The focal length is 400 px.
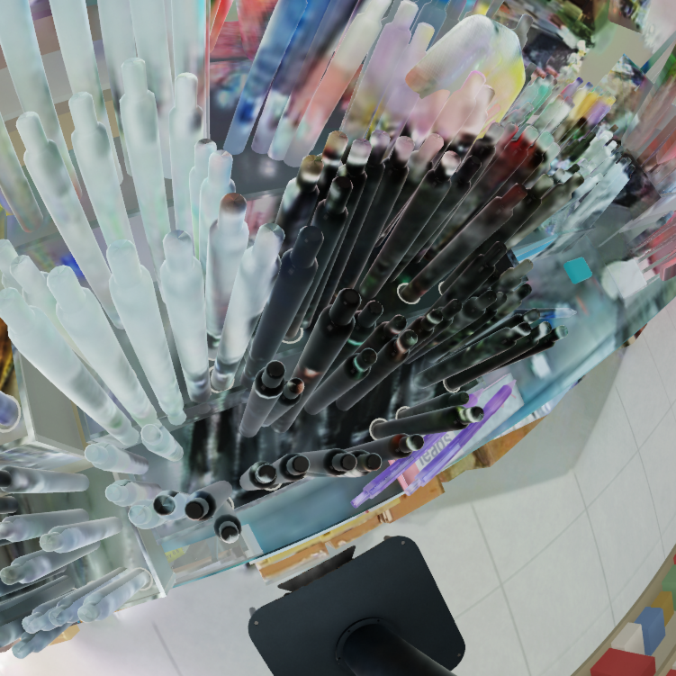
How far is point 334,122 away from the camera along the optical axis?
0.190 meters

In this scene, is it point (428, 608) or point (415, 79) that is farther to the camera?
point (428, 608)

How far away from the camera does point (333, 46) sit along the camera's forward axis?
125mm

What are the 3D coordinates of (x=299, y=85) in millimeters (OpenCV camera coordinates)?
(-13, -102, 140)

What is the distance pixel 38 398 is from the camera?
0.387ft

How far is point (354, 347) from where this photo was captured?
153 mm

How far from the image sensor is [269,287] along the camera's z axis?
9.9 centimetres

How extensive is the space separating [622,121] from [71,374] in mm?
580

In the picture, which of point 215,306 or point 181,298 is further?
point 215,306

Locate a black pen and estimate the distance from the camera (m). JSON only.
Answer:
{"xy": [399, 374], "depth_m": 0.241}

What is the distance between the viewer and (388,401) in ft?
0.764

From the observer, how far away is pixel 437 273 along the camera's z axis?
7.16 inches

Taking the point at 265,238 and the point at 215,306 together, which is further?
the point at 215,306

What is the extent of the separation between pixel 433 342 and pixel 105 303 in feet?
0.530

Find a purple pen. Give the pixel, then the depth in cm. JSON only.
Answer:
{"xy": [381, 478], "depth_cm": 26.3}

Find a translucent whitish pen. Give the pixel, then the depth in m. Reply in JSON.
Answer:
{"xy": [249, 280], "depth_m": 0.094}

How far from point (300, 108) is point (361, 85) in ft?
0.100

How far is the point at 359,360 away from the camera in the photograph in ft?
0.457

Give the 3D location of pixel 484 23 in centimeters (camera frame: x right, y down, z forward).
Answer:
(5.3, -10.4, 10.0)

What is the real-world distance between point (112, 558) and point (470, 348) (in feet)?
0.726
